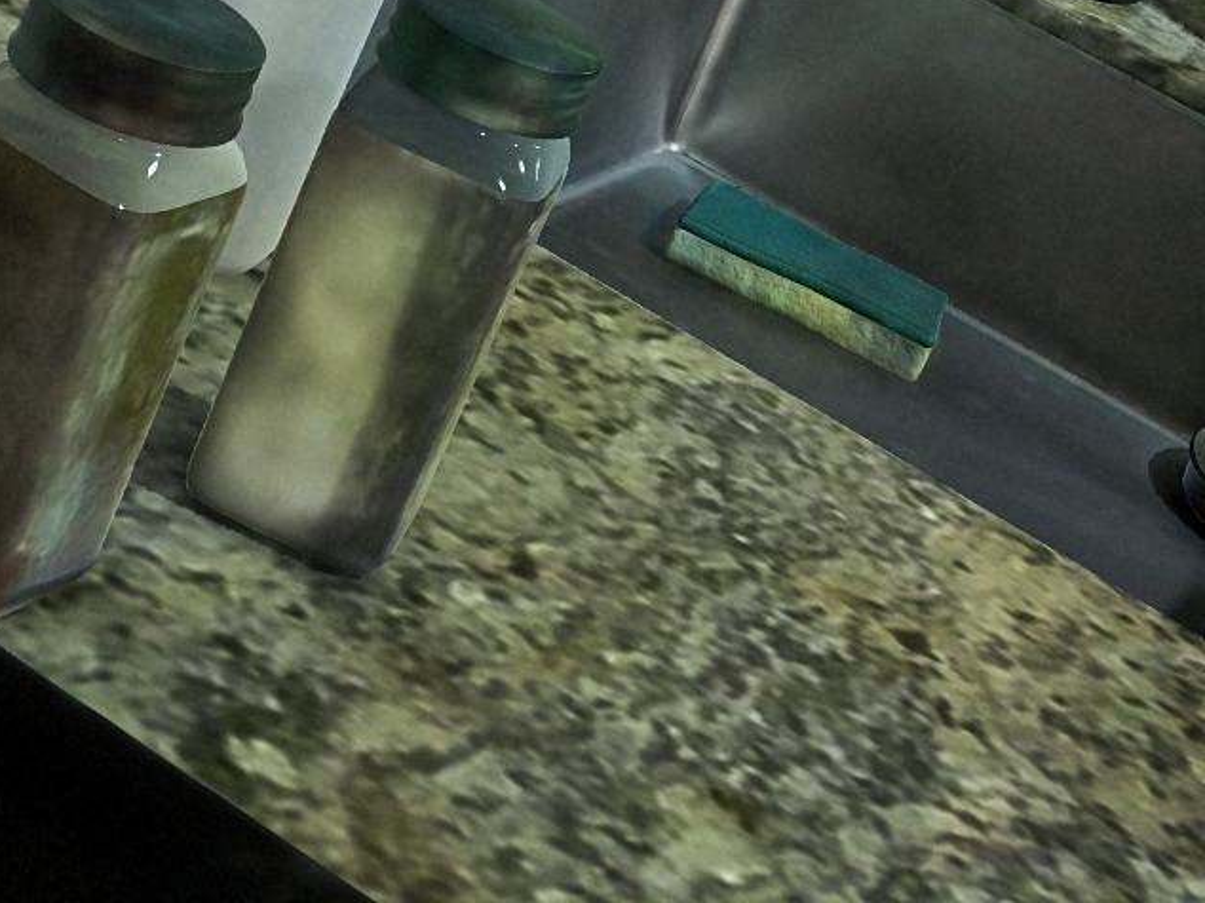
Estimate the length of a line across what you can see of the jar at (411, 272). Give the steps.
Physical span ~ 4.7 cm
Endpoints: (289, 218), (503, 313)
Span in the image = sqrt((503 - 289)**2 + (313 - 218)**2) = 234 px
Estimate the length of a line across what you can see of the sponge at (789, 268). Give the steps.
Physical span ~ 11.2 cm
Endpoints: (682, 214), (935, 341)
Span in the image = sqrt((935 - 682)**2 + (341 - 214)**2) = 283 px
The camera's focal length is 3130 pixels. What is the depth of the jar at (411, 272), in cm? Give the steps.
Distance from the camera = focal length * physical span / span in the image = 3130 * 4.7 / 234 = 62.9 cm
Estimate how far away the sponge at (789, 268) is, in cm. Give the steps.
Distance from the camera = focal length * physical span / span in the image = 3130 * 11.2 / 283 = 123.9 cm
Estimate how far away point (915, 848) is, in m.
0.634
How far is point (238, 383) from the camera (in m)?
0.636
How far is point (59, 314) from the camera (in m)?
0.547
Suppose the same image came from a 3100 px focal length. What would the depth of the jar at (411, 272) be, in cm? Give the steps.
Distance from the camera = focal length * physical span / span in the image = 3100 * 4.7 / 234 = 62.3 cm
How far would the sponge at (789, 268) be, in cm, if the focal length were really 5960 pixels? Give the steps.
Distance from the camera = focal length * physical span / span in the image = 5960 * 11.2 / 283 = 235.9 cm
